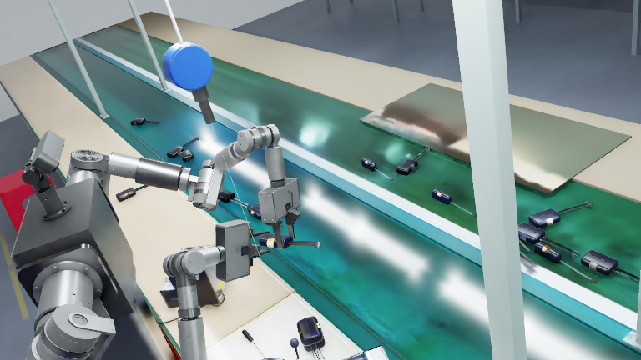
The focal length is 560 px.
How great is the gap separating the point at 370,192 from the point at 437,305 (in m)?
0.675

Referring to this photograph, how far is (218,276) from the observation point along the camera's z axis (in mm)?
1502

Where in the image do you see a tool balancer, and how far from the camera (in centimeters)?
(192, 71), 82.1 centimeters

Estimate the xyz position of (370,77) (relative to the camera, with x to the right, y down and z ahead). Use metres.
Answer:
(0.293, -0.597, 3.252)

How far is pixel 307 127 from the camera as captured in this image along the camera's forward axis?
2893 mm

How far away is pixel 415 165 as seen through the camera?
2.285 m

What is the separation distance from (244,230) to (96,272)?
1.323ft

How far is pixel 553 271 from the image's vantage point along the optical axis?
64.50 inches

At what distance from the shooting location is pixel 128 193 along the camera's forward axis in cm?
263.5

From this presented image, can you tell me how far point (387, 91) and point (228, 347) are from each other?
1.785 m

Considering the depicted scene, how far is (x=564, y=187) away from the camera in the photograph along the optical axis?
1.966 meters

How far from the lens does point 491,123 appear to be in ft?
2.441

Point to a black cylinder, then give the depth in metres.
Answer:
(204,105), 0.858 metres

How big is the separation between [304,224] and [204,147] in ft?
3.444

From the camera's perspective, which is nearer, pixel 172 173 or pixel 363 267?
pixel 172 173

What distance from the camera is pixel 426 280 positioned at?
172.9cm

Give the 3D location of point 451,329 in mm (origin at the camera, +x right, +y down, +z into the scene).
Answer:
(359, 412, 1542)

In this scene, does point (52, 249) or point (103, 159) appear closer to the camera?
point (52, 249)

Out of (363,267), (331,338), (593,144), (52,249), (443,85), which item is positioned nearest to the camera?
(52,249)
